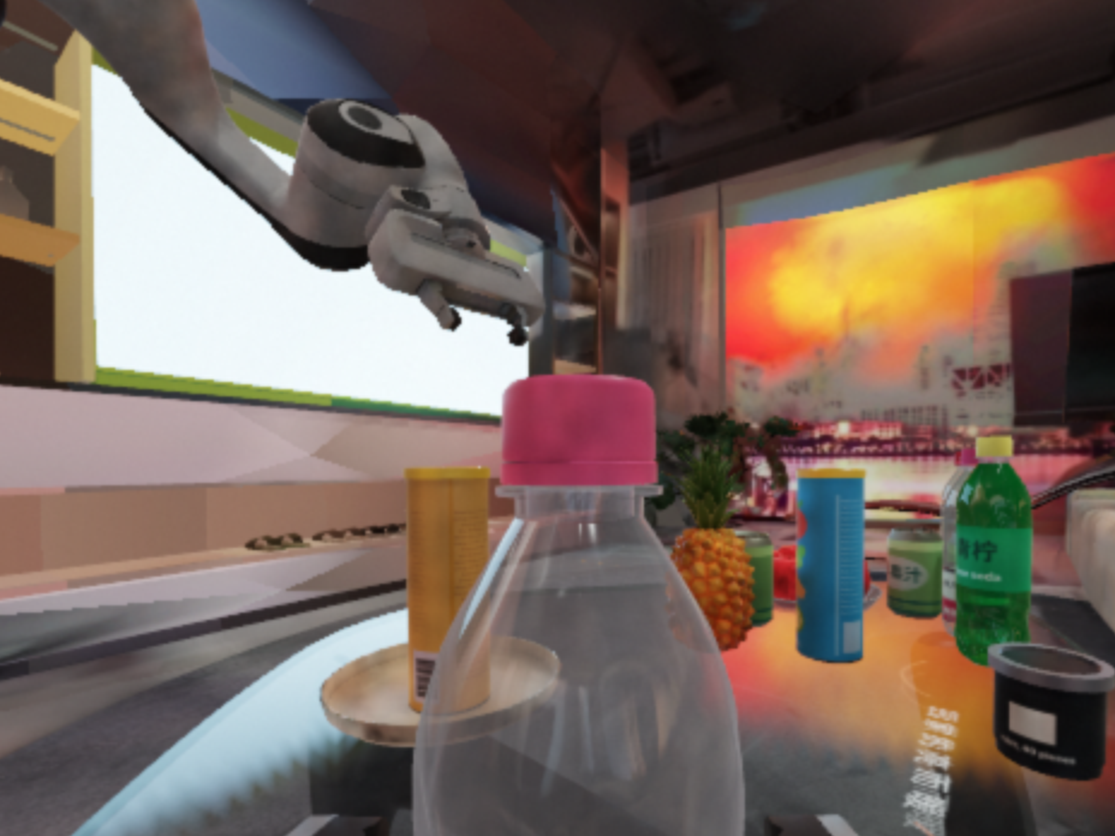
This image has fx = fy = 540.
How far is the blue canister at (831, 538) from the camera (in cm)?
55.4
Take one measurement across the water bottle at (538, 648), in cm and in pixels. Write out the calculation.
Actual span ~ 5.0 cm
Endpoints: (439, 648), (717, 648)
Span in pixels = 717 - 439 = 278 px
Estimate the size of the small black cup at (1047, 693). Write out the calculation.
Actual span ~ 9.1 cm
Endpoints: (1038, 773), (1053, 646)
Span in pixels = sqrt((1053 - 1038)**2 + (773 - 646)**2) = 128 px
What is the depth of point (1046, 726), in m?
0.352
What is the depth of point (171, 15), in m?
0.500
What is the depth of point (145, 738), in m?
1.183
